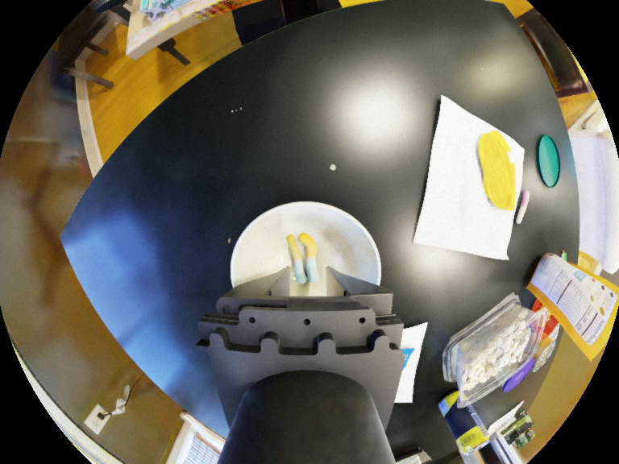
The camera sees the clear container at pixel (451, 348) at a depth of 0.246 metres.
Looking at the gummy worm at pixel (297, 257) and pixel (305, 346), what sits nearer the lens is pixel (305, 346).
The estimated distance from the gummy worm at pixel (297, 257) to the drink can at pixel (467, 421) is 0.411 metres.
Of the drink can at pixel (467, 421) and the snack pouch at pixel (553, 277), the more remote from the camera is the drink can.
From the viewpoint of this photo, pixel (193, 168) is 0.200 metres away.
Seen from the camera, the napkin at pixel (457, 188) lies at a depth of 0.204 metres.
distance from the napkin at pixel (457, 188) to pixel (304, 209) is roughly 0.177 metres
Straight-line distance, the snack pouch at pixel (553, 277) to the clear container at pixel (451, 348): 0.199 metres.
